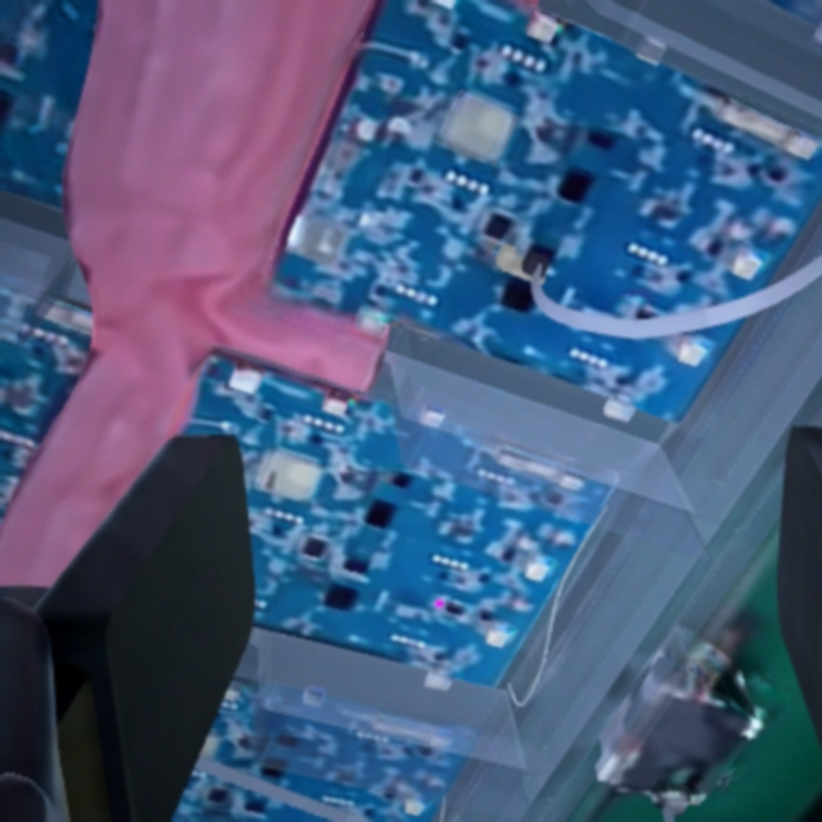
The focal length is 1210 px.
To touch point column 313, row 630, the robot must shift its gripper 0.083 m left, 0.179 m down and 0.274 m forward.
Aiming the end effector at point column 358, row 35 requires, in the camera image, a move up.
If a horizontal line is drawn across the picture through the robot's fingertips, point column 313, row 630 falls below it.
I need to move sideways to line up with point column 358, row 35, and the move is 0.049 m left.
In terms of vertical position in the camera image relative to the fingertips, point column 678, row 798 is further down.
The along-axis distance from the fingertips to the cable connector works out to 0.243 m.
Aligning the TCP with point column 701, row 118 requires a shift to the right.
